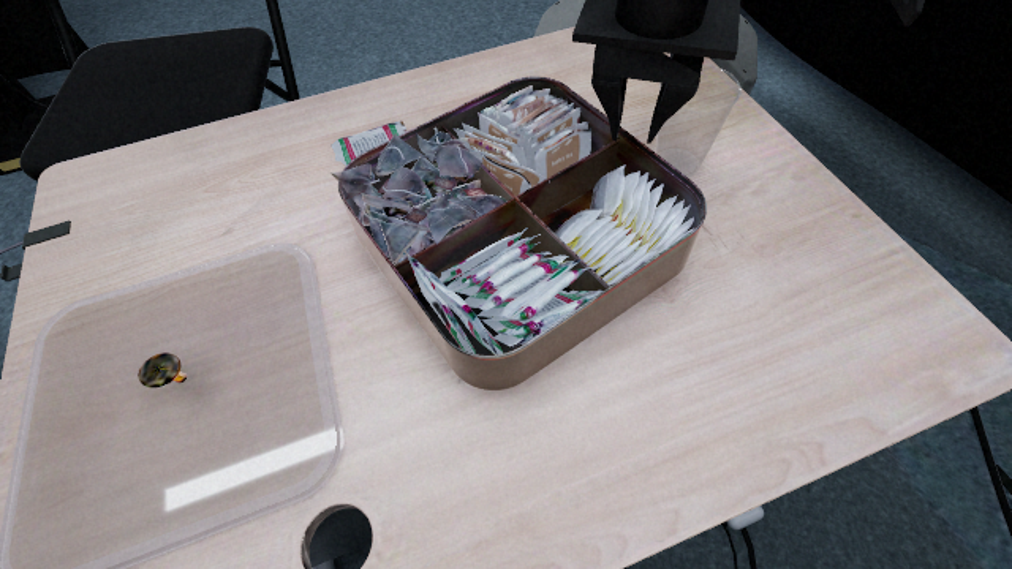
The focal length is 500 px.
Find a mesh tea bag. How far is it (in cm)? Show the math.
Location: (456, 166)
Edge pixels: (438, 168), (479, 168)
Size in the image = 479 - 438 = 41 px
Actual size ≈ 3.7 cm
Distance from the camera = focal length × actual size / size in the image = 500 × 3.7 / 41 = 45.1 cm
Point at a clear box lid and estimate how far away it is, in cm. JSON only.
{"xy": [117, 419], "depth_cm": 40.2}
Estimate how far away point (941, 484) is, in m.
0.919
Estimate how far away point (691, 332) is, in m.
0.430
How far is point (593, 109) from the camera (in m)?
0.498
